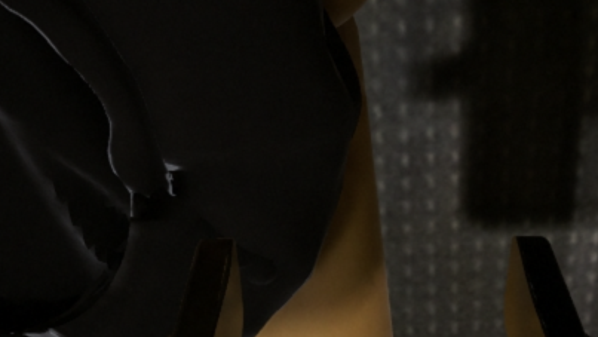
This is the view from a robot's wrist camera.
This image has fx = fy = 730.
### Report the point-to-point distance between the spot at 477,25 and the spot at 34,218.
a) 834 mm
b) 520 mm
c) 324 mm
b

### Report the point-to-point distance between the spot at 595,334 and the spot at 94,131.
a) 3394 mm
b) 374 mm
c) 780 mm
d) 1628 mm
c

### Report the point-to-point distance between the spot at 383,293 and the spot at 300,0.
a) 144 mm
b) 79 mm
a

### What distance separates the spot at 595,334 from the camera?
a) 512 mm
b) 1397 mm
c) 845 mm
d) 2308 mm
c

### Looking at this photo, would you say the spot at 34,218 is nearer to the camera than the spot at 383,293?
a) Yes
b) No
a

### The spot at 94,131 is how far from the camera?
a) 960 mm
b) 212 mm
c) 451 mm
b

